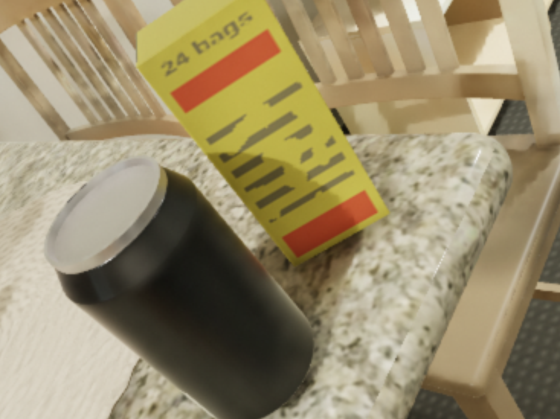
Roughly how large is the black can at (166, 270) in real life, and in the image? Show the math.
True size ≈ 12.7 cm
Edges: (76, 193), (300, 385)
Size in the image = √((300 - 76)² + (385 - 193)²) = 295 px
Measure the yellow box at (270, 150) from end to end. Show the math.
True size ≈ 14.6 cm
Edges: (181, 1), (329, 247)
Size in the image = √((329 - 181)² + (247 - 1)²) = 287 px
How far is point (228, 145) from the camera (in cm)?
27.9
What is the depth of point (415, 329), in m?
0.27
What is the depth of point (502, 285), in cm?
59.3
